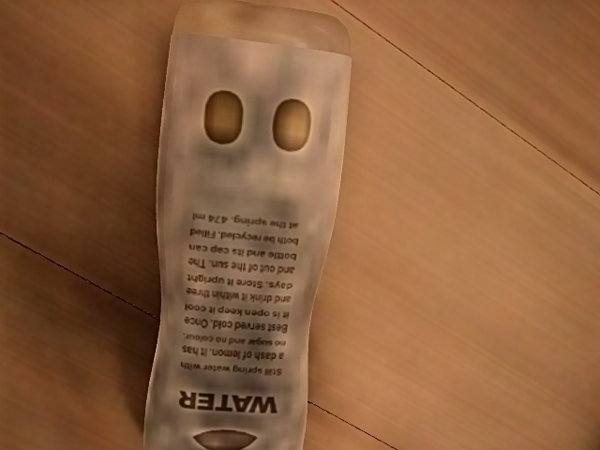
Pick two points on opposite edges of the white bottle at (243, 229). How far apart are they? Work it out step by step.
Physical size ≈ 5.4 cm
Edge pixels: (156, 221), (330, 237)
Apparent size = √((330 - 156)² + (237 - 221)²) = 175 px
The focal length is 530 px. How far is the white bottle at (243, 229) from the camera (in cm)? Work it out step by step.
Depth = focal length × physical size / apparent size = 530 × 5.4 / 175 = 16.4 cm
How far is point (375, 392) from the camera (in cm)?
23.9
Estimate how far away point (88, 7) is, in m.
0.194
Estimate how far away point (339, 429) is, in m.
0.242
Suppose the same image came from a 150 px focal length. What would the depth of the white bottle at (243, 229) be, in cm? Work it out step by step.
Depth = focal length × physical size / apparent size = 150 × 5.4 / 175 = 4.6 cm
